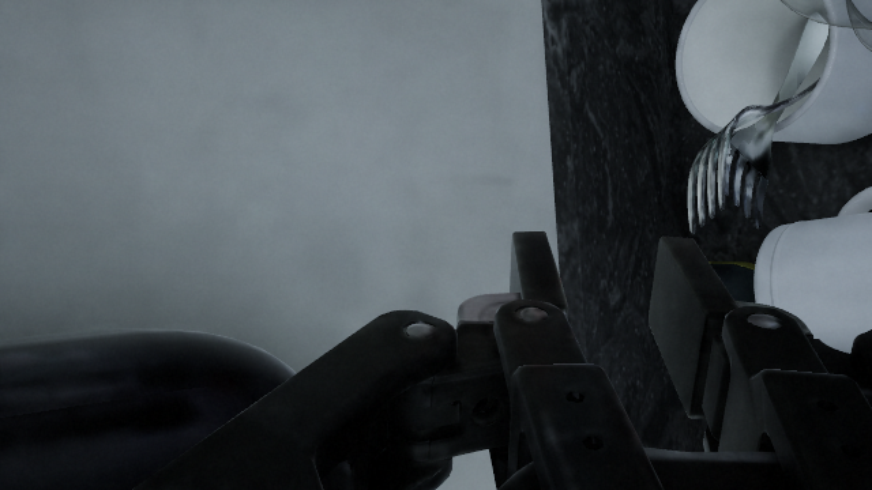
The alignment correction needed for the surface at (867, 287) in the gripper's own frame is 14.2 centimetres right and 7.5 centimetres down.
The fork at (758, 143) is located 19.3 centimetres from the end effector's fingertips.
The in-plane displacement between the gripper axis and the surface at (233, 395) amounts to 8.8 centimetres left and 3.9 centimetres down.
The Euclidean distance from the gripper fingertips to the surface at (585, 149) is 26.9 centimetres.
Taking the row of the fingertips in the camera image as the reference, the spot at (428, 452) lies below it.
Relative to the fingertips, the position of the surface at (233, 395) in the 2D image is lower.
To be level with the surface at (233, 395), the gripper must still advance 0.9 centimetres.
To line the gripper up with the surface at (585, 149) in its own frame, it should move 3.5 centimetres right and 4.6 centimetres down.
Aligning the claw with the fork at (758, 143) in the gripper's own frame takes 9.2 centimetres right and 1.6 centimetres down.
